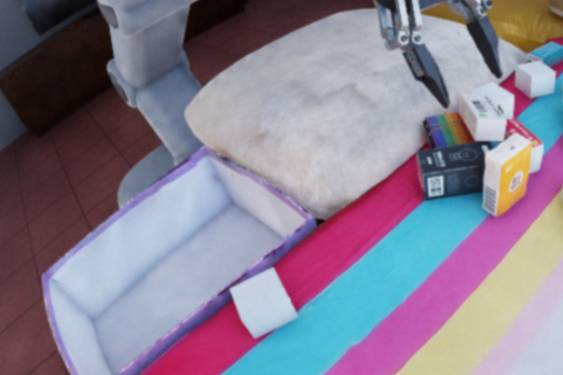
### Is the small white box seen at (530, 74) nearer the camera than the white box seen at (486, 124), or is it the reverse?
white box

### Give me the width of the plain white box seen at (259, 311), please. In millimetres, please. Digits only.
45

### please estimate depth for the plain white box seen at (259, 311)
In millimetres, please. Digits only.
354

